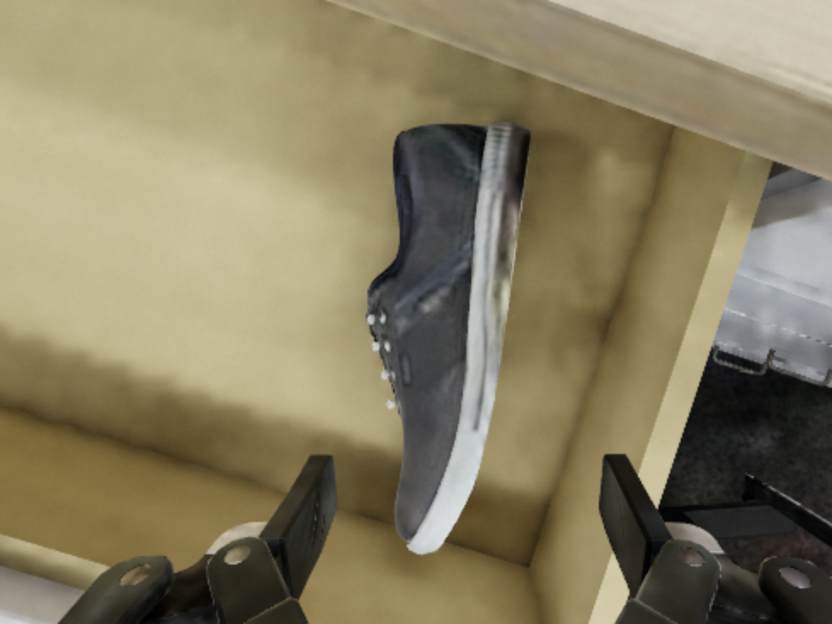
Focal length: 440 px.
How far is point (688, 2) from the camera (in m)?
0.122
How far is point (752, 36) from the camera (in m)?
0.123
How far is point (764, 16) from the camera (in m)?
0.123
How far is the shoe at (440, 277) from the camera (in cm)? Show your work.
Actual size ~ 22.0 cm
Edge pixels: (405, 540), (462, 124)
Size in pixels = sqrt((462 - 405)**2 + (540 - 124)**2) = 420 px
Distance from the camera = focal length * actual size / size in pixels = 440 * 22.0 / 420 = 23.0 cm
